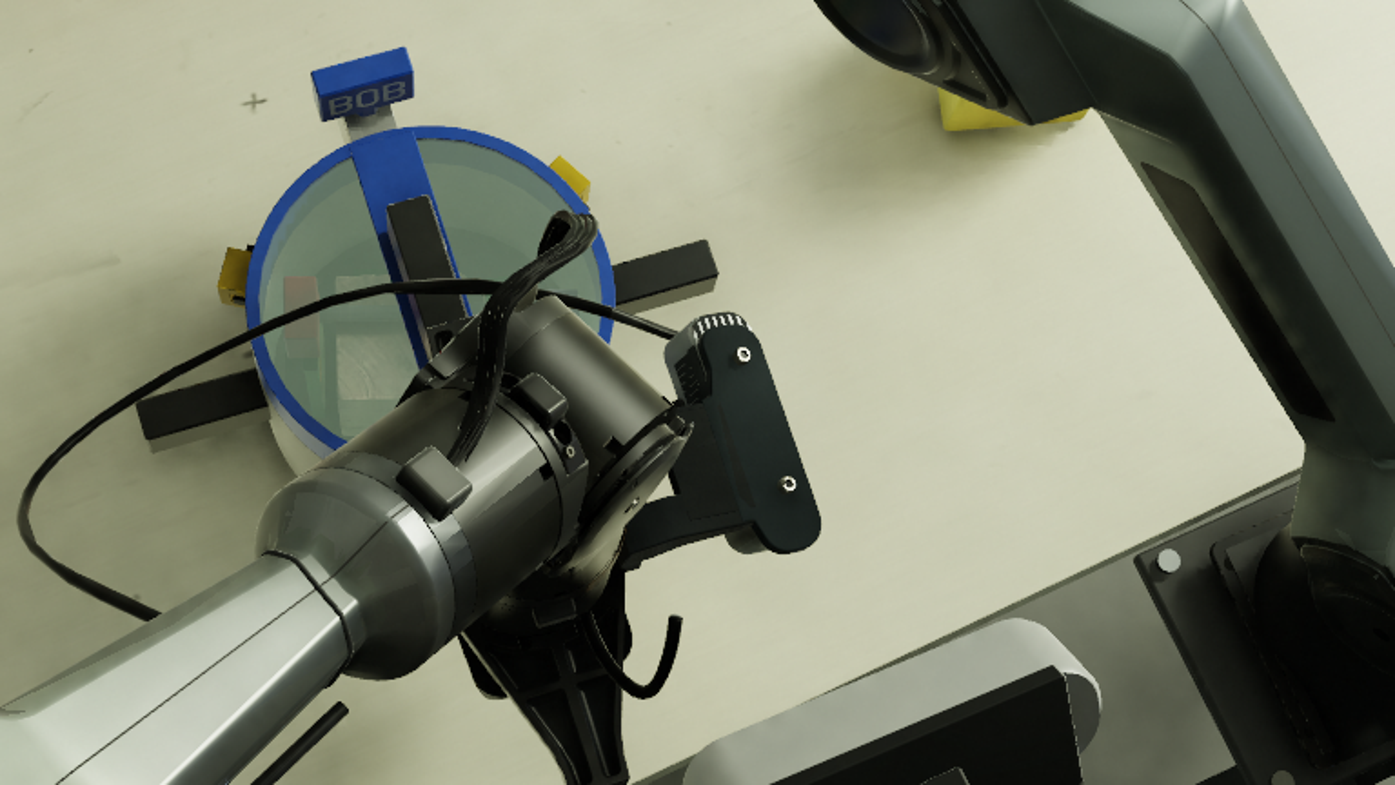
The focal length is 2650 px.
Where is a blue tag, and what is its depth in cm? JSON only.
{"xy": [364, 75], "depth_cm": 95.8}
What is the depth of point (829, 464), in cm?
105.2
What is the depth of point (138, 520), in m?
1.020
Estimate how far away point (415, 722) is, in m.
1.008
